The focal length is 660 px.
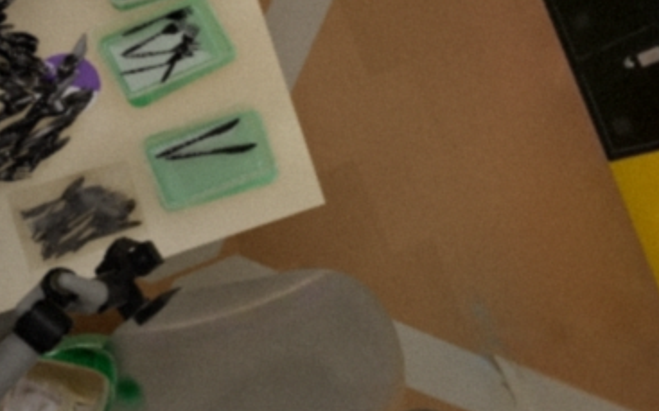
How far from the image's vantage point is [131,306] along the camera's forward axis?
3.569 feet

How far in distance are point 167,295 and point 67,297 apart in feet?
0.547

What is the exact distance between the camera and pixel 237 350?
158.0 centimetres

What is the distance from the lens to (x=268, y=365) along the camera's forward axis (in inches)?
63.11

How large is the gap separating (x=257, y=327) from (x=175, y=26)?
71.7cm

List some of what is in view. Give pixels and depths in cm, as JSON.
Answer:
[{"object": "clear tray", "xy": [212, 29], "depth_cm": 131.0}]

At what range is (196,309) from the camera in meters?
1.535

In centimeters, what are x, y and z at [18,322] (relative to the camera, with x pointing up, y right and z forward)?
(-15.9, -42.7, 94.5)

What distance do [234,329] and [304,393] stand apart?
0.765 ft

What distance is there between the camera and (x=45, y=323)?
0.949 m

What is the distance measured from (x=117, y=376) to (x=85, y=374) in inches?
4.08

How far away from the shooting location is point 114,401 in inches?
56.53

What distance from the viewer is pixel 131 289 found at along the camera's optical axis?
1080 mm

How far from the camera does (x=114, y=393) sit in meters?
1.401

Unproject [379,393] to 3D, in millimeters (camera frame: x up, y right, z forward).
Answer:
(-455, 123, 1640)
